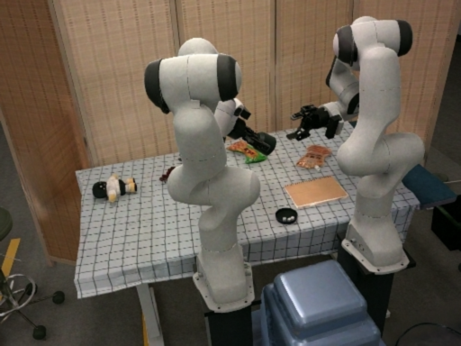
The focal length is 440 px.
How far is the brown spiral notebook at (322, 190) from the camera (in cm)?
176.8
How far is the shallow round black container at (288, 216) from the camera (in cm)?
155.0
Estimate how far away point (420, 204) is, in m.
1.628
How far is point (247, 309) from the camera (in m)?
1.400
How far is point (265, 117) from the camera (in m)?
2.285
